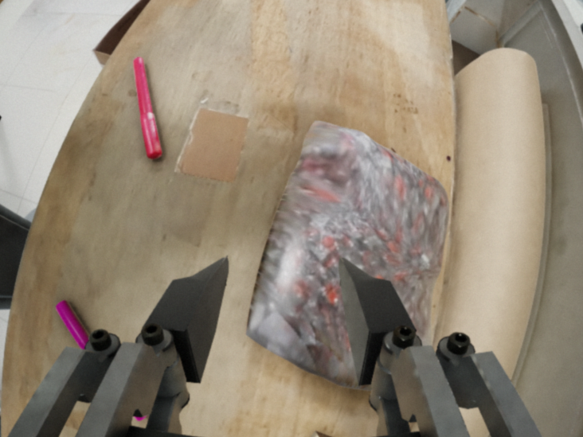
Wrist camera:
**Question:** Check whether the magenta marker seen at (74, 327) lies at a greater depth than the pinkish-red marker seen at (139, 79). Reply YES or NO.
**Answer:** NO

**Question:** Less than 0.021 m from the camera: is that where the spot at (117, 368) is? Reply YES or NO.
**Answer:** NO

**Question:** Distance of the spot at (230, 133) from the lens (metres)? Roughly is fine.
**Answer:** 0.32

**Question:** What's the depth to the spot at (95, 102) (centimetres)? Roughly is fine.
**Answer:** 30

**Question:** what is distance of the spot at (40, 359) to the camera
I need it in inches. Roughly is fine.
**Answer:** 9

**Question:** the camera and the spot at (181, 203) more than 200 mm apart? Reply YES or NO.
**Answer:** YES

